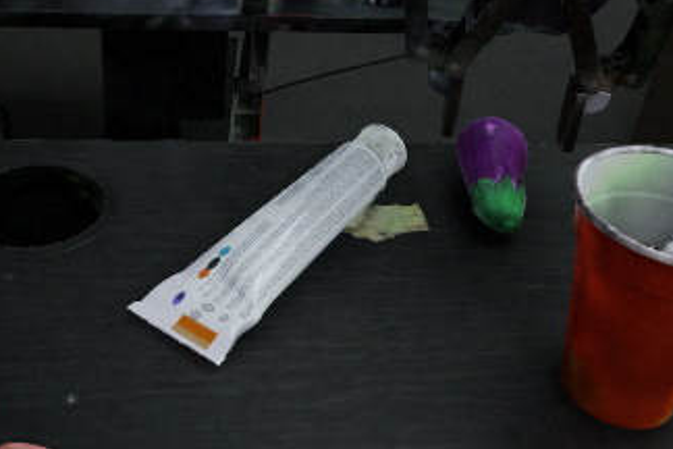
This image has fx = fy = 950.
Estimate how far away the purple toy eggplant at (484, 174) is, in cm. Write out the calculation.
Physical size ≈ 3.3 cm
Edges: (463, 174), (522, 174)
Size in pixels = 522 − 463 = 59 px
Depth = focal length × physical size ÷ size in pixels = 950 × 3.3 ÷ 59 = 53.1 cm
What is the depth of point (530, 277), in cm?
47.6
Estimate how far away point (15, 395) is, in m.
0.381
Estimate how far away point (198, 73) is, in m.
0.950
